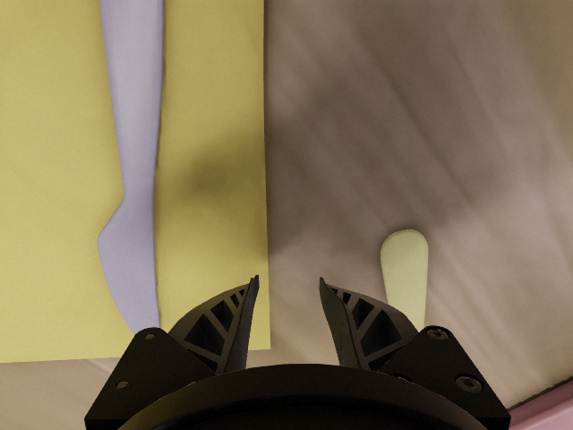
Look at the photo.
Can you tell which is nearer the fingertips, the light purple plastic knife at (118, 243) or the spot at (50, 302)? The light purple plastic knife
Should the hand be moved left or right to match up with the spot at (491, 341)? Right
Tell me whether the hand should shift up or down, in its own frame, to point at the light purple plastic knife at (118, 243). Up
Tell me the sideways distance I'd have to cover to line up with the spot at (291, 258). 0.1 cm left
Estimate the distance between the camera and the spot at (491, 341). 22.5 cm
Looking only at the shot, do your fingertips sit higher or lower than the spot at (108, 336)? Higher
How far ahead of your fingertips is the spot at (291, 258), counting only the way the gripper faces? 2.1 cm
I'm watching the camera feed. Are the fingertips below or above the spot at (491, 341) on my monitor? Above
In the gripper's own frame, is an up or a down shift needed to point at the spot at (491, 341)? Down
